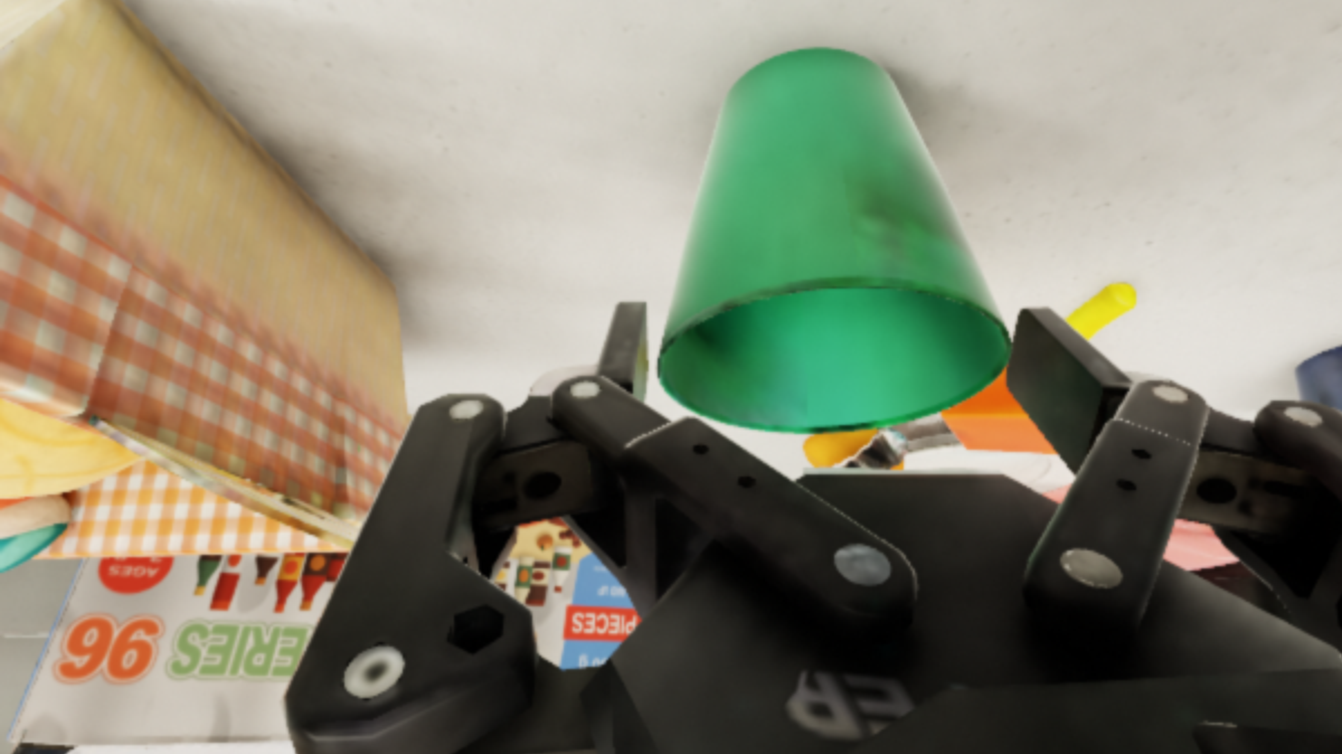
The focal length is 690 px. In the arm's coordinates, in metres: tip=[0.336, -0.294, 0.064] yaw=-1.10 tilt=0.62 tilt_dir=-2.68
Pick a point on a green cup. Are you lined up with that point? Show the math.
Green cup: pixel (880, 330)
Going straight down, the gripper lands at: (805, 142)
Offset right in the image ≈ 0.020 m
Offset up in the image ≈ -0.019 m
Image right, in the arm's axes = (cos(yaw), sin(yaw)) = (cos(-1.10), sin(-1.10)) = (0.454, -0.891)
Image up, in the arm's axes = (-sin(yaw), cos(yaw)) = (0.891, 0.454)
Move = offset right · image right + offset up · image up = 0.020 · (0.454, -0.891) + (-0.019) · (0.891, 0.454) = (-0.008, -0.026) m
Target = tip + move = (0.336, -0.294) + (-0.008, -0.026) = (0.328, -0.320) m
Distance to move = √((-0.008)² + (-0.026)²) = 0.027 m
Lined up (within 0.02 m)? 0.027 ≥ 0.02, so no
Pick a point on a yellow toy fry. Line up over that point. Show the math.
Yellow toy fry: pixel (1101, 309)
Going straight down, the gripper lands at: (805, 142)
Offset right in the image ≈ 0.133 m
Offset up in the image ≈ -0.089 m
Image right, in the arm's axes = (cos(yaw), sin(yaw)) = (cos(-1.10), sin(-1.10)) = (0.454, -0.891)
Image up, in the arm's axes = (-sin(yaw), cos(yaw)) = (0.891, 0.454)
Move = offset right · image right + offset up · image up = 0.133 · (0.454, -0.891) + (-0.089) · (0.891, 0.454) = (-0.019, -0.159) m
Target = tip + move = (0.336, -0.294) + (-0.019, -0.159) = (0.317, -0.453) m
Distance to move = √((-0.019)² + (-0.159)²) = 0.160 m
Lined up before the move (within 0.02 m)? 0.160 ≥ 0.02, so no
